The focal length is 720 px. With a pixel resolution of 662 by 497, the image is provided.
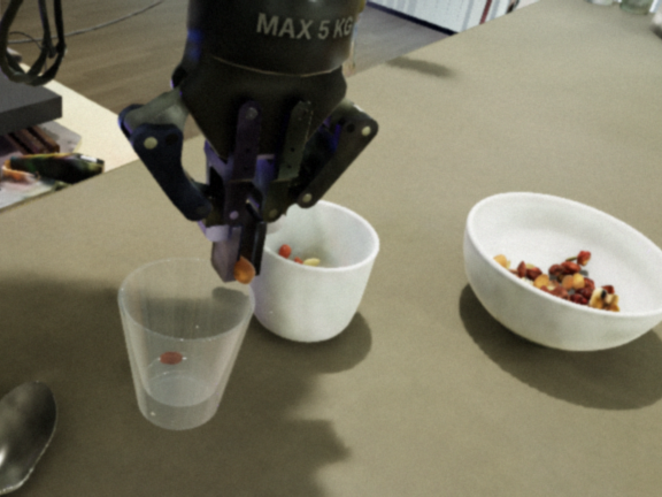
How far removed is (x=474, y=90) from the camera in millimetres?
1027

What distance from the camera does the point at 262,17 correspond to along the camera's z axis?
287 millimetres

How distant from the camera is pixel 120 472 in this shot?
0.400m

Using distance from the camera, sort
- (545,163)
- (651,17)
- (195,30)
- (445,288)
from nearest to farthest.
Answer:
1. (195,30)
2. (445,288)
3. (545,163)
4. (651,17)

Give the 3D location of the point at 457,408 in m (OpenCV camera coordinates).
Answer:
(0.086, 0.109, 0.489)

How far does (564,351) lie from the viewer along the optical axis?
563 mm

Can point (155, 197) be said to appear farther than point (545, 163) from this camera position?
No

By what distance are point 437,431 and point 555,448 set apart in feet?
0.263

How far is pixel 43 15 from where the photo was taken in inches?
14.69

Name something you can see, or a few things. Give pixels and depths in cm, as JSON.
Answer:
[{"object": "clear cup", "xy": [162, 338], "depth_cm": 37.3}, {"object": "cranberry", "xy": [586, 258], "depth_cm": 59.6}]

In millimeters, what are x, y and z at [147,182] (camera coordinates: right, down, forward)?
(-169, -61, 661)

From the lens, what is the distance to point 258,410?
45.6 centimetres

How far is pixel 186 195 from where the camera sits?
34.0cm

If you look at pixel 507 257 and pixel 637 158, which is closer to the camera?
pixel 507 257

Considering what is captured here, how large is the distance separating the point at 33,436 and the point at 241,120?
21.6cm

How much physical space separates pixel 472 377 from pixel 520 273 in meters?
0.119

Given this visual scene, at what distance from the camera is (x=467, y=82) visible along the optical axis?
3.446 feet

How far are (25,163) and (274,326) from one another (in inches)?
14.66
